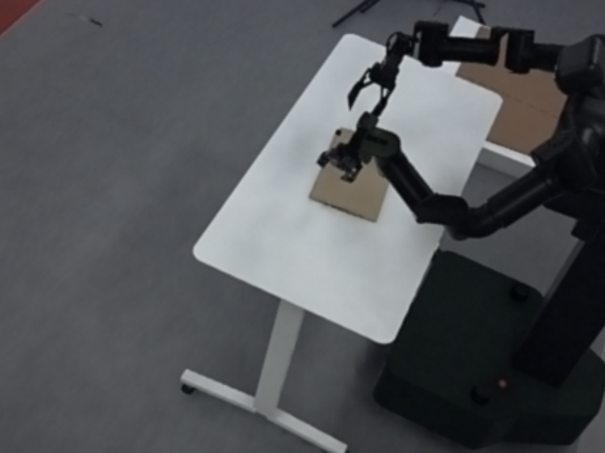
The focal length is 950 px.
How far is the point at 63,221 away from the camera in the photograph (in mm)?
3605

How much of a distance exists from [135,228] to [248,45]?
1265mm

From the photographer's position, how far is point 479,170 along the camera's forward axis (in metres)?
4.173

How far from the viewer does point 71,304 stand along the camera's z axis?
3364mm

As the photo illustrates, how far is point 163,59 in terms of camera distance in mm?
4317

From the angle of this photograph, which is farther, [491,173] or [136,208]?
[491,173]

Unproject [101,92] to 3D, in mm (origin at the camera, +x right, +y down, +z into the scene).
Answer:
(-865, -578, 4109)

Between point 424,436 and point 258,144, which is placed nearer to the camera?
point 424,436

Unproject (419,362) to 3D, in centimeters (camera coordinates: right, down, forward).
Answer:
(37.8, 43.6, 304.1)

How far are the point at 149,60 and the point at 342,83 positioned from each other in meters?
1.422

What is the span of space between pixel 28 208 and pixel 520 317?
1869 millimetres

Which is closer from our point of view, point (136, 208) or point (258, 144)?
point (136, 208)

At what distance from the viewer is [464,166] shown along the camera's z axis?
300.0 centimetres

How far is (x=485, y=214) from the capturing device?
7.477 ft

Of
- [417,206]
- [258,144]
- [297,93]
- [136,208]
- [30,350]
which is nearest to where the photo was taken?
[417,206]

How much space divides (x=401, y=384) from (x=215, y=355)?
696mm

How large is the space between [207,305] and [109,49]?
147.5cm

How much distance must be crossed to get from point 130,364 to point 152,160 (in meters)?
0.988

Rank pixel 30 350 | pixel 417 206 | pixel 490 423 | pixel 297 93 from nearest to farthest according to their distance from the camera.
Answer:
pixel 417 206, pixel 490 423, pixel 30 350, pixel 297 93

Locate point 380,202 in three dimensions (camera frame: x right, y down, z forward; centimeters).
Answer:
(23.2, -7.2, 282.2)

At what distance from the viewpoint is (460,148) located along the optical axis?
305.4cm

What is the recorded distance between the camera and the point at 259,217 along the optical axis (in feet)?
8.874

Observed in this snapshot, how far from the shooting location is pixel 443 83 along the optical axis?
3.262m
